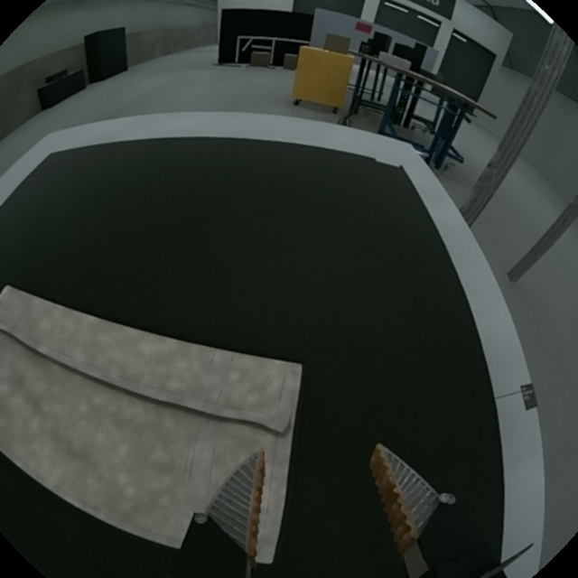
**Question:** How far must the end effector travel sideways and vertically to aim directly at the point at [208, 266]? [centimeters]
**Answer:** 11.3 cm left and 6.5 cm up should do it.

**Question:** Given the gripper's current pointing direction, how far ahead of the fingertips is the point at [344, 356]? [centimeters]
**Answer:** Roughly 16.7 cm ahead of the tips.

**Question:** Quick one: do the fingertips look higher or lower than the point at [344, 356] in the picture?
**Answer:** The fingertips are lower in the picture.

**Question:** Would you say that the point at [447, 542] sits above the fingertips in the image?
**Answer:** No.

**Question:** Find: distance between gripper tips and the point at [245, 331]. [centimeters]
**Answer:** Close to 18.3 cm.

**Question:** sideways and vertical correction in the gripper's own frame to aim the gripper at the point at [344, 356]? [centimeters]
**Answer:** In the gripper's frame, pointing the fingers straight at the point at [344, 356] calls for a shift of 4.4 cm right and 2.3 cm down.

